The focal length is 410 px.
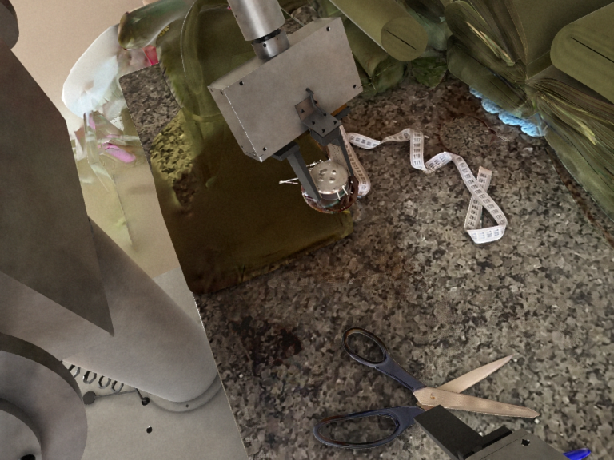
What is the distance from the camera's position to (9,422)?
213 millimetres

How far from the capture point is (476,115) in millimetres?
657

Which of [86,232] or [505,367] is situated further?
[505,367]

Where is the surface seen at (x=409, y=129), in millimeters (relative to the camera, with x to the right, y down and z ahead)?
(156, -153, 626)

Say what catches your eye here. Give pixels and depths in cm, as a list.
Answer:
- scissors [449, 399]: 44.7 cm
- pin holder [336, 198]: 51.2 cm
- white tape measure [472, 225]: 55.4 cm
- rolled green fabric [414, 33]: 63.6 cm

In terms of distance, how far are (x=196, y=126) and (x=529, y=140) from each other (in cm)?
52.2

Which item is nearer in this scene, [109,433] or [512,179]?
[512,179]

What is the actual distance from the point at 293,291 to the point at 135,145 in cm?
138.6

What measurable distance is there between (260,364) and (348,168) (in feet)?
0.85

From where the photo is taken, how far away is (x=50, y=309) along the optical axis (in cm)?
28.7

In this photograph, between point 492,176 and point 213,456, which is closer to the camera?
point 492,176

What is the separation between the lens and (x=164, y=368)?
2.206 feet

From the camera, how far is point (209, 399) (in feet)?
2.89

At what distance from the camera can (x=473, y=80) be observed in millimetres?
669

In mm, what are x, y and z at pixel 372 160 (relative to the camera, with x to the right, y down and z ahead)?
(100, -105, 626)

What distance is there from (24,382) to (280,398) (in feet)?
0.98

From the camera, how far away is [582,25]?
476 millimetres

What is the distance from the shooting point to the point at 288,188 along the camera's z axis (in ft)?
1.96
